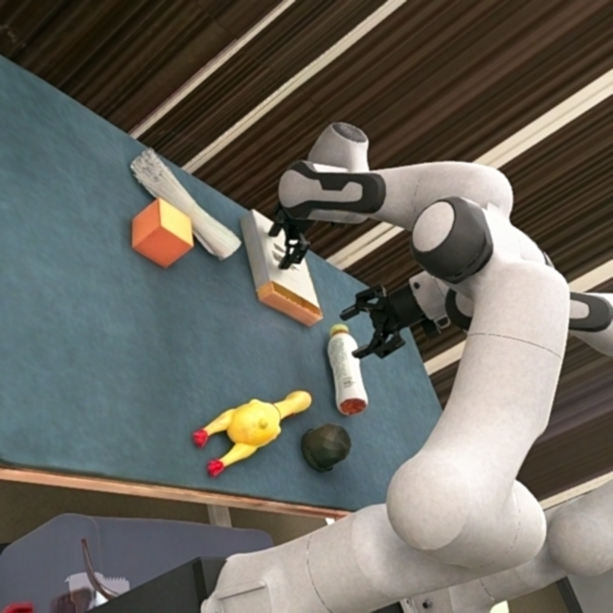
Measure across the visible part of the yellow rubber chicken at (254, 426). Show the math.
Real size: about 7.1 cm
Edge pixels: (243, 405), (265, 444)
Size in pixels = sqrt((265 - 243)^2 + (444 - 405)^2) = 45 px
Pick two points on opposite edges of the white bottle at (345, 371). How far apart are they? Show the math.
Real size: about 5.6 cm
Edge pixels: (333, 374), (359, 369)
Size in pixels = sqrt((359 - 333)^2 + (374 - 369)^2) = 26 px
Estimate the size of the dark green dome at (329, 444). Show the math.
Real size: about 7.9 cm
Edge pixels: (310, 454), (348, 435)
Size in pixels = sqrt((348 - 310)^2 + (454 - 435)^2) = 42 px
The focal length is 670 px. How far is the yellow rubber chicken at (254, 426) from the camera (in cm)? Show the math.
Depth = focal length * real size / size in pixels = 670 * 7.1 / 45 = 105.7 cm
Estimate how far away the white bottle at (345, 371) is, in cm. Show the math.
Depth = focal length * real size / size in pixels = 670 * 5.6 / 26 = 144.3 cm
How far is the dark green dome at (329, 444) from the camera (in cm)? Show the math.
Depth = focal length * real size / size in pixels = 670 * 7.9 / 42 = 126.0 cm
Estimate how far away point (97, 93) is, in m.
1.49
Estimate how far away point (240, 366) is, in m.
1.18
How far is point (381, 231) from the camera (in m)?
2.01
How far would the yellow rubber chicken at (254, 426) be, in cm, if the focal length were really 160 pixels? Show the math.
Depth = focal length * real size / size in pixels = 160 * 7.1 / 45 = 25.2 cm
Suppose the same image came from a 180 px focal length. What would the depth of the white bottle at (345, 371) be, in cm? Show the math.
Depth = focal length * real size / size in pixels = 180 * 5.6 / 26 = 38.8 cm
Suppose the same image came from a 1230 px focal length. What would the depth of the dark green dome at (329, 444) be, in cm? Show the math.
Depth = focal length * real size / size in pixels = 1230 * 7.9 / 42 = 231.4 cm
